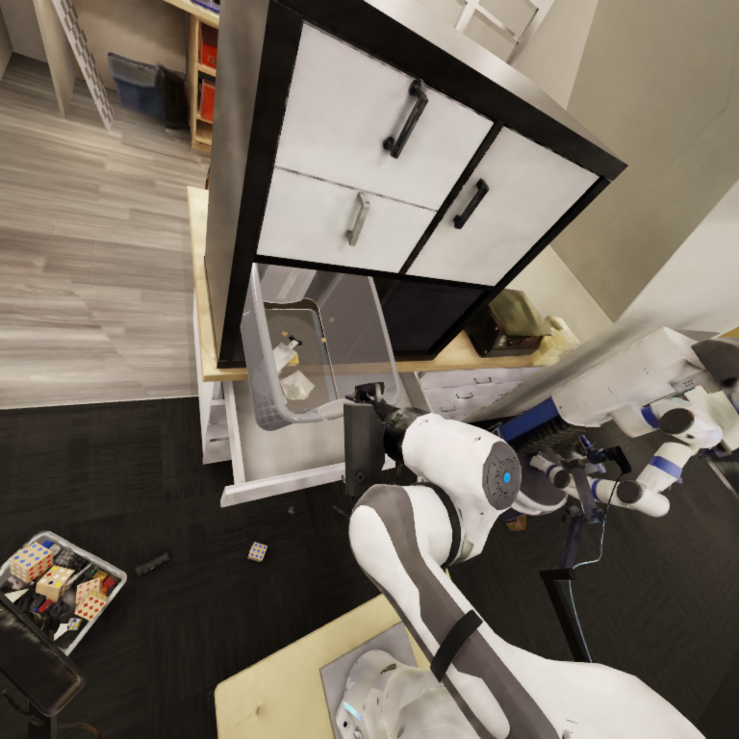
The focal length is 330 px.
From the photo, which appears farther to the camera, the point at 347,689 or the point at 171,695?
the point at 171,695

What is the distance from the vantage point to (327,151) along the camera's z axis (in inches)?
19.55

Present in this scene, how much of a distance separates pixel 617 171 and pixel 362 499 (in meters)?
0.87

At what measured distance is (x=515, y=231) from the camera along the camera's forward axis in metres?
0.78

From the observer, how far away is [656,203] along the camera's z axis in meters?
1.11

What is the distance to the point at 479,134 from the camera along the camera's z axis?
0.55m

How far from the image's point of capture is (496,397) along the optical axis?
1.89 metres

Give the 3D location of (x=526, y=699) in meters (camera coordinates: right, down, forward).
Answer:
(0.113, 0.236, 0.235)

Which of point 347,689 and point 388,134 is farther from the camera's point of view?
point 347,689

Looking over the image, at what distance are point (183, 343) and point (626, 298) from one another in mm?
2156

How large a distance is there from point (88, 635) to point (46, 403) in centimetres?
90.6

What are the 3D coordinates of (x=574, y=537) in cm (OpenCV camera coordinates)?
(44.8, 36.6, 71.5)

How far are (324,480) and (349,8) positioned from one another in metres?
0.96

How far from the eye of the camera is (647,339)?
1.29 m

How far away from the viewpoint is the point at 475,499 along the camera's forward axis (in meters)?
0.35

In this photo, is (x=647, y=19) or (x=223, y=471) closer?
(x=647, y=19)

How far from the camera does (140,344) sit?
1692 mm
